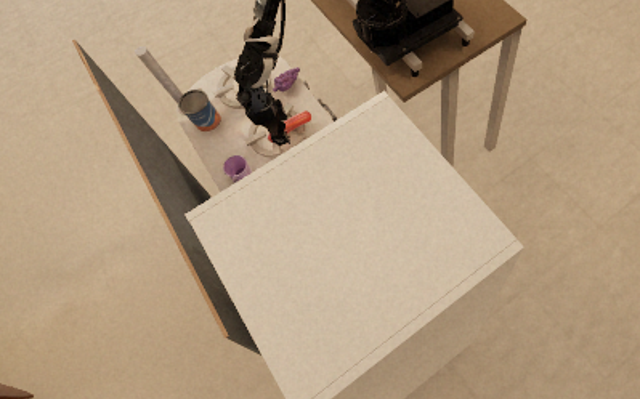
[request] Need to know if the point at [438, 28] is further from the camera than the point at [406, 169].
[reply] yes
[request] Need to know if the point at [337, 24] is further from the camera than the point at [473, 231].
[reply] yes
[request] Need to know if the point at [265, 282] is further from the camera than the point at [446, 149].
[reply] no
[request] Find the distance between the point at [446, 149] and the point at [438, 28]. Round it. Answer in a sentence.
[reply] The distance from the point at [446, 149] to the point at [438, 28] is 45 centimeters.
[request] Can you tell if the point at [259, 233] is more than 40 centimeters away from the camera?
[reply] yes
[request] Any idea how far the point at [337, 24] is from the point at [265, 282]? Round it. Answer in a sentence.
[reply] Going straight from the point at [337, 24] to the point at [265, 282] covers 73 centimeters.
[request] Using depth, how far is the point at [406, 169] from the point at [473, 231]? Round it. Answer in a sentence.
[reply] The distance from the point at [406, 169] to the point at [473, 231] is 12 centimeters.
